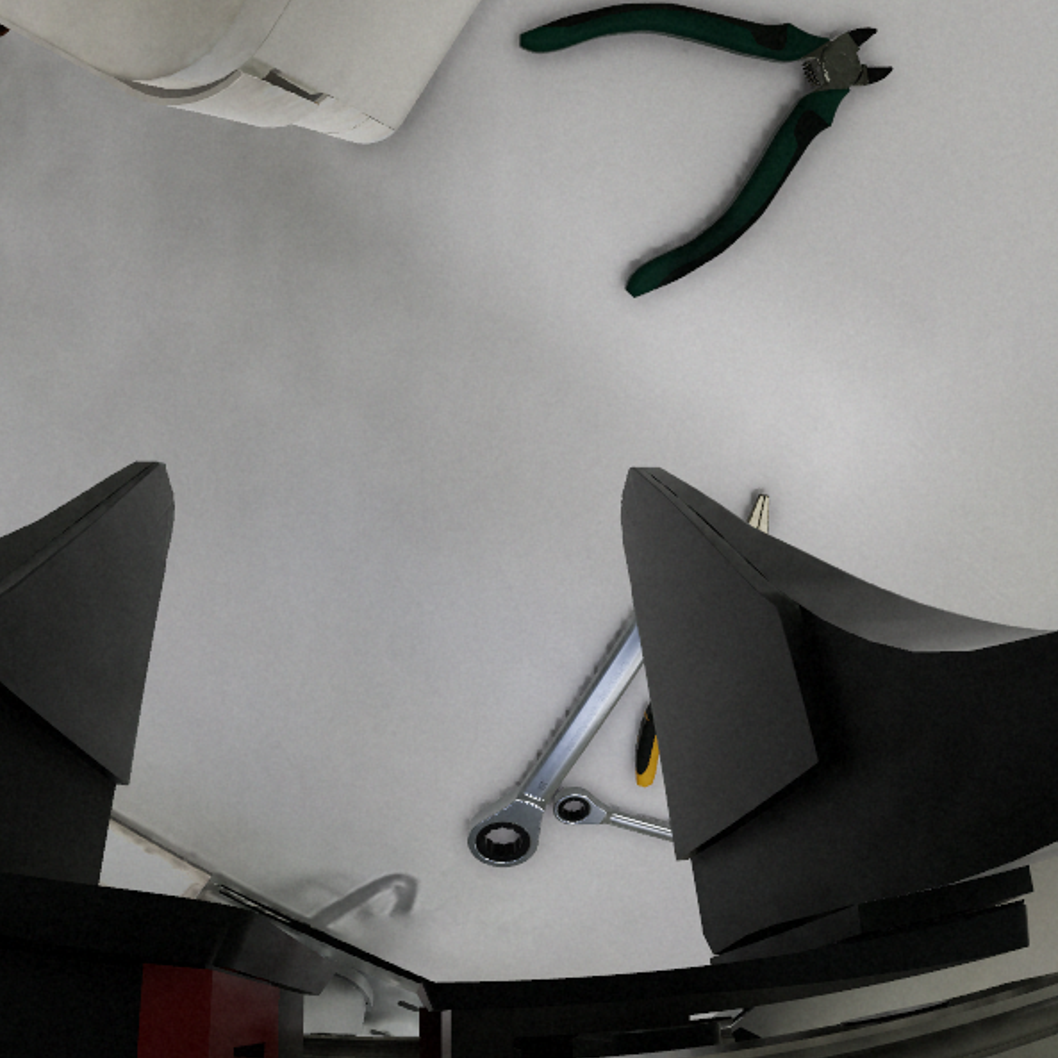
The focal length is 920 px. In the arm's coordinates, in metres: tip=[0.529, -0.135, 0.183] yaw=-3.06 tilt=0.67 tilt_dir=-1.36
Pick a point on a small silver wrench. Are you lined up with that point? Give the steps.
Small silver wrench: at (589, 816)
Spot straight below the gripper: (466, 279)
Gap right in the image ≈ 0.076 m
Gap up in the image ≈ -0.282 m
Image right, in the arm's axes = (cos(yaw), sin(yaw)) = (cos(-3.06), sin(-3.06)) = (-0.997, -0.082)
Image up, in the arm's axes = (-sin(yaw), cos(yaw)) = (0.082, -0.997)
Move = gap right * image right + gap up * image up = 0.076 * (-0.997, -0.082) + (-0.282) * (0.082, -0.997) = (-0.099, 0.275) m
Goal = tip + move = (0.529, -0.135) + (-0.099, 0.275) = (0.430, 0.140) m
Distance to move = sqrt((-0.099)^2 + 0.275^2) = 0.292 m
Lined up (within 0.02 m)? 0.292 >= 0.02, so no
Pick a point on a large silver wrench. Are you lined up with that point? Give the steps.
Large silver wrench: at (586, 723)
Spot straight below the gripper: (466, 279)
Gap right in the image ≈ 0.067 m
Gap up in the image ≈ -0.218 m
Image right, in the arm's axes = (cos(yaw), sin(yaw)) = (cos(-3.06), sin(-3.06)) = (-0.997, -0.082)
Image up, in the arm's axes = (-sin(yaw), cos(yaw)) = (0.082, -0.997)
Move = gap right * image right + gap up * image up = 0.067 * (-0.997, -0.082) + (-0.218) * (0.082, -0.997) = (-0.085, 0.212) m
Goal = tip + move = (0.529, -0.135) + (-0.085, 0.212) = (0.444, 0.077) m
Distance to move = sqrt((-0.085)^2 + 0.212^2) = 0.228 m
Lined up (within 0.02 m)? 0.228 >= 0.02, so no
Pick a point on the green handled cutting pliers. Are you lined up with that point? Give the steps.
Green handled cutting pliers: at (837, 74)
Spot straight below the gripper: (466, 279)
Gap right in the image ≈ 0.161 m
Gap up in the image ≈ 0.101 m
Image right, in the arm's axes = (cos(yaw), sin(yaw)) = (cos(-3.06), sin(-3.06)) = (-0.997, -0.082)
Image up, in the arm's axes = (-sin(yaw), cos(yaw)) = (0.082, -0.997)
Move = gap right * image right + gap up * image up = 0.161 * (-0.997, -0.082) + 0.101 * (0.082, -0.997) = (-0.152, -0.114) m
Goal = tip + move = (0.529, -0.135) + (-0.152, -0.114) = (0.377, -0.249) m
Distance to move = sqrt((-0.152)^2 + (-0.114)^2) = 0.190 m
Lined up (within 0.02 m)? 0.190 >= 0.02, so no
